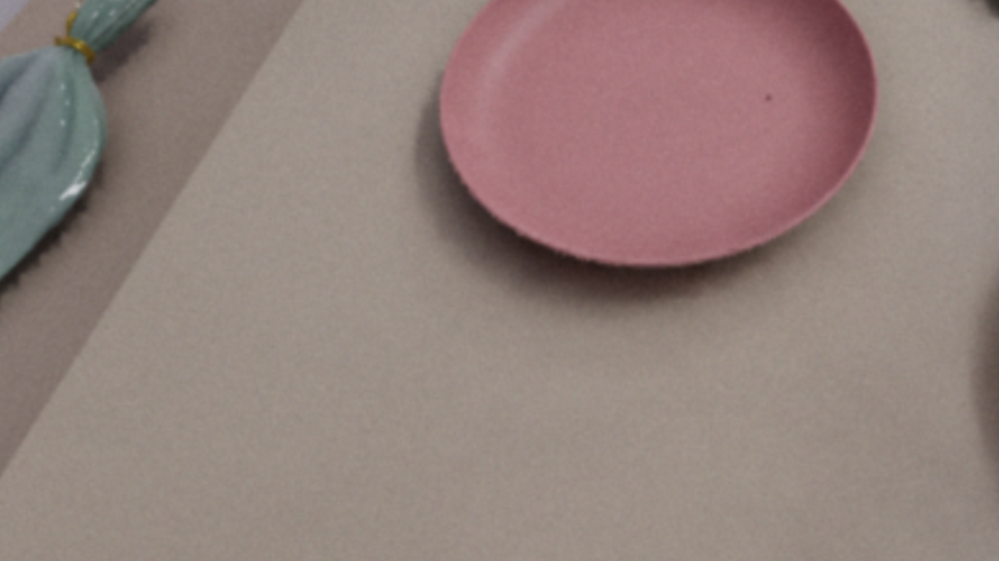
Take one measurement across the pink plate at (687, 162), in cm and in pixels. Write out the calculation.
True size ≈ 19.1 cm
Edges: (440, 99), (878, 99)
Size in the image = 878 - 440 = 438 px
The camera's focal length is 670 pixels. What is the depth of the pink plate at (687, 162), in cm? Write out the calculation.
Depth = focal length × true size / size in the image = 670 × 19.1 / 438 = 29.2 cm
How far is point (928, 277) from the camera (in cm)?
25.7
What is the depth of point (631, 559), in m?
0.22
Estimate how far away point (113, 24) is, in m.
0.35
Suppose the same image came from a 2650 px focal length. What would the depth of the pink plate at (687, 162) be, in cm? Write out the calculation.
Depth = focal length × true size / size in the image = 2650 × 19.1 / 438 = 115.6 cm
